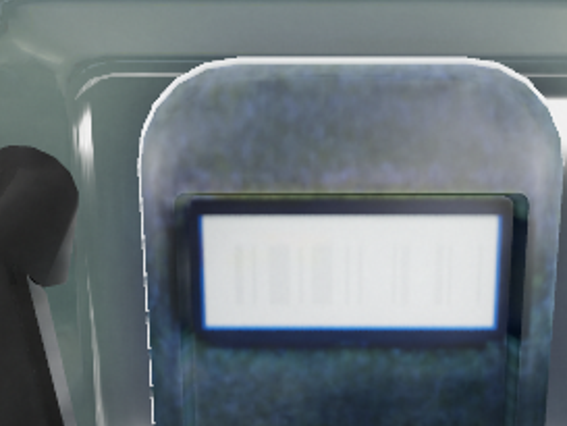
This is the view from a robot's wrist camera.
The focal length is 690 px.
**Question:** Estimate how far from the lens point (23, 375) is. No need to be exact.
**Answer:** About 7 centimeters

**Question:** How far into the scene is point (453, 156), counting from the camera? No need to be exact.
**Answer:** About 8 centimeters

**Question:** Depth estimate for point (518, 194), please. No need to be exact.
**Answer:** About 8 centimeters

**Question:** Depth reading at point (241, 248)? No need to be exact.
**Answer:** About 9 centimeters

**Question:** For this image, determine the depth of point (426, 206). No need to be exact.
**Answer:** About 9 centimeters

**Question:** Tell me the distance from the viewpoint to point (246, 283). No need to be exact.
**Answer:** About 9 centimeters

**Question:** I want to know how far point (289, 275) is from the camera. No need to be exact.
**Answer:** About 9 centimeters

